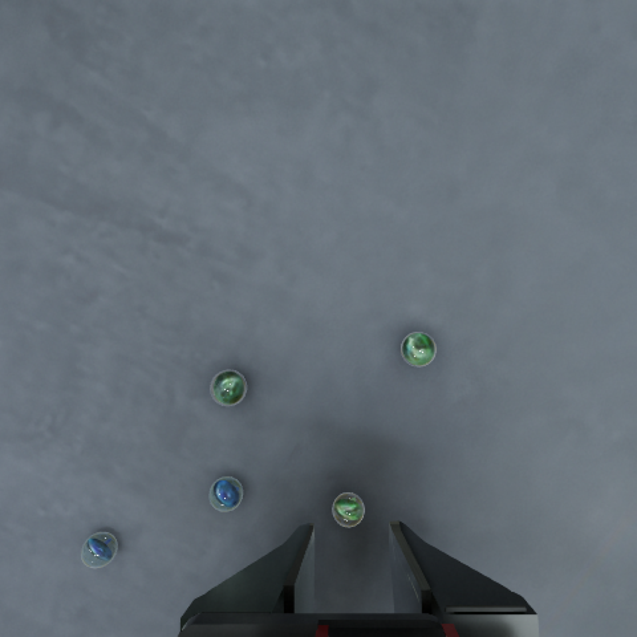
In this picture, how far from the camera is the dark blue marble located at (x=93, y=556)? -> 18.9cm.
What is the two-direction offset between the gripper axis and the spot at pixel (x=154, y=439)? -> Left by 8.4cm / up by 4.4cm.
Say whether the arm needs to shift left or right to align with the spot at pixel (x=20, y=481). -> Left.
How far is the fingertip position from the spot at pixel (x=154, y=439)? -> 9.5cm.
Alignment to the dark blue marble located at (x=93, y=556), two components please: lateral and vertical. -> Left by 10.7cm / down by 0.2cm.
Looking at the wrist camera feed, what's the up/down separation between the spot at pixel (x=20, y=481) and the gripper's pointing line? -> Up by 2.7cm.
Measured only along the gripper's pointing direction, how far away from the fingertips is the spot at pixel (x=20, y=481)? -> 1.1cm.
